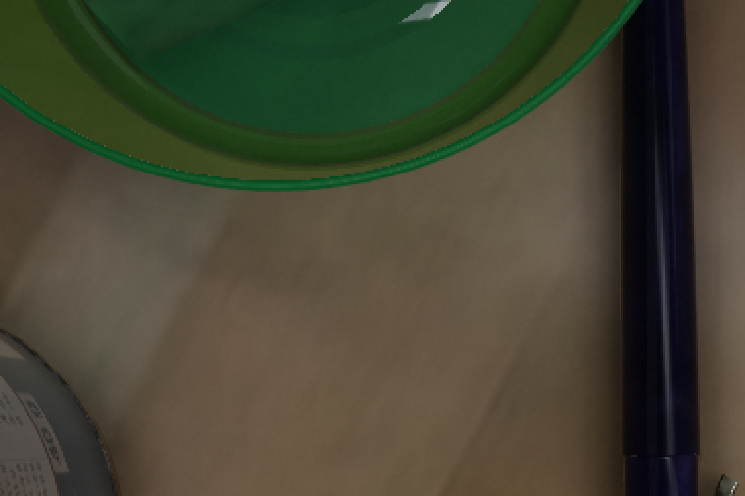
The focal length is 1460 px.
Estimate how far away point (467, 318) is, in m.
0.242
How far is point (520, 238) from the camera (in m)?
0.243
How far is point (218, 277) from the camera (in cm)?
24.2
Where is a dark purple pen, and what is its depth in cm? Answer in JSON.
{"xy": [667, 191], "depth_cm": 23.1}
